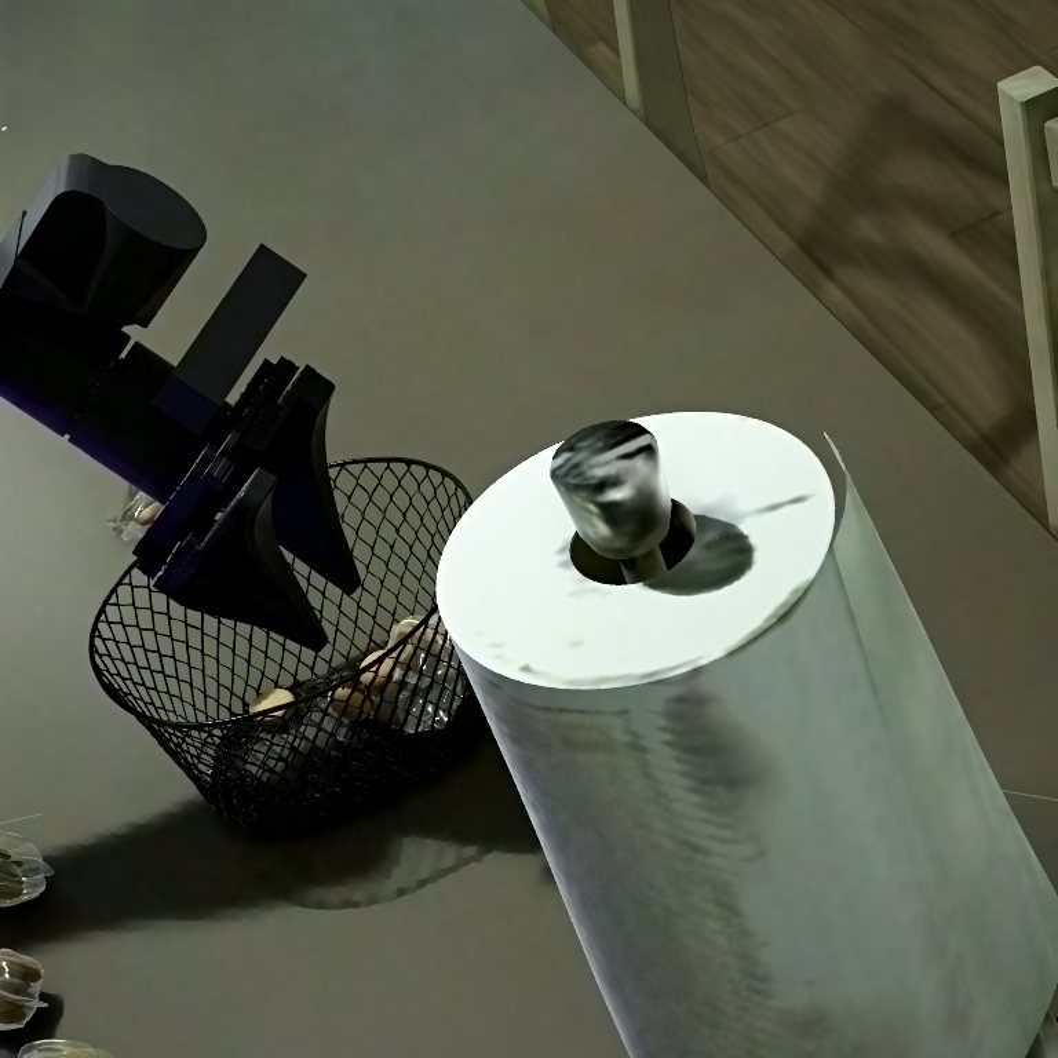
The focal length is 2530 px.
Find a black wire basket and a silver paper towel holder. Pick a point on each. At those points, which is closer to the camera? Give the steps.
Black wire basket: pixel (408, 773), depth ≈ 124.6 cm
Silver paper towel holder: pixel (602, 460), depth ≈ 80.3 cm
Compare the depths: 80.3 < 124.6
Closer: silver paper towel holder
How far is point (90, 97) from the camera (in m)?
2.022
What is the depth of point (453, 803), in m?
1.225
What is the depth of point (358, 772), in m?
1.266
